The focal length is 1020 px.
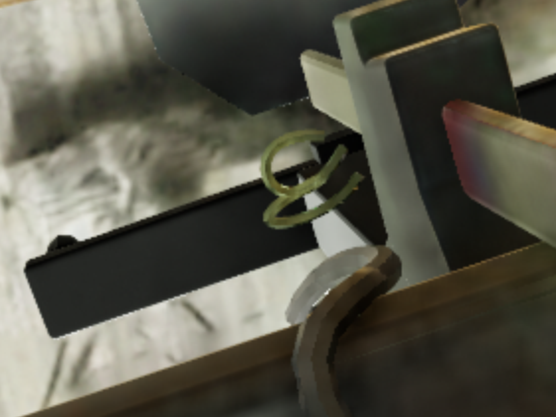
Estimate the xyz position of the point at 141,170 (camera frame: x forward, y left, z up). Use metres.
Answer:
(0.937, 0.125, 0.035)

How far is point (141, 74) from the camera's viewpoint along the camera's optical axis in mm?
918

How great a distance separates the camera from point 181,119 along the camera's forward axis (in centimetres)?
93.3

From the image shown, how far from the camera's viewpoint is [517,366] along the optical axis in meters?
0.165

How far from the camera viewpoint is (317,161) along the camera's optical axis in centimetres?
86.4

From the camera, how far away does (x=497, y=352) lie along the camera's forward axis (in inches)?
6.43

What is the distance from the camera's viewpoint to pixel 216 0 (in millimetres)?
913

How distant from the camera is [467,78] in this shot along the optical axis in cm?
20.6

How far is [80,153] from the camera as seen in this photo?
923mm

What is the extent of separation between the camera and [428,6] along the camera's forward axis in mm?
225
